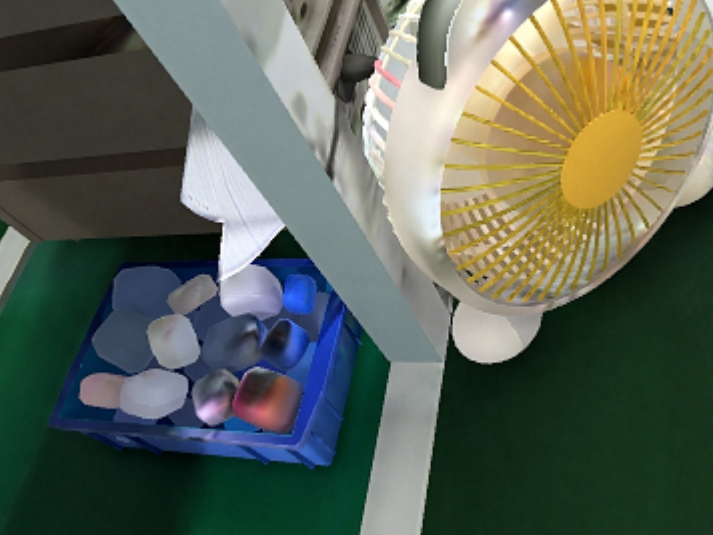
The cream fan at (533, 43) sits fourteen inches from the camera.
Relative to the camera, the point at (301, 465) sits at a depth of nineteen inches.
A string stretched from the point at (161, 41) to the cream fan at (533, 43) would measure seven inches.
